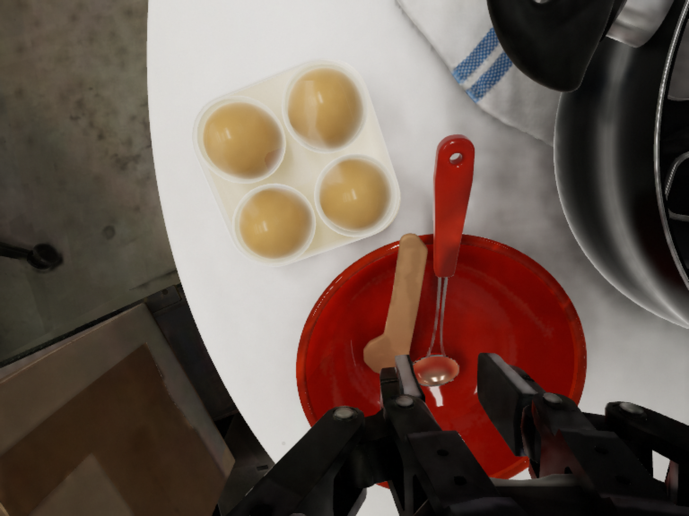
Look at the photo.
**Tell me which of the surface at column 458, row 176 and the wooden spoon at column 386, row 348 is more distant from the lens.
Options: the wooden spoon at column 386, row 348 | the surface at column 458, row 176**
the wooden spoon at column 386, row 348

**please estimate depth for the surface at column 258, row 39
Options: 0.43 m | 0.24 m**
0.24 m

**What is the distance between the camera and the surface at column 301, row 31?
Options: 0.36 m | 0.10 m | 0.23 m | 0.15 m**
0.23 m

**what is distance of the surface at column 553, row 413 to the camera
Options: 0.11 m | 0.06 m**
0.11 m

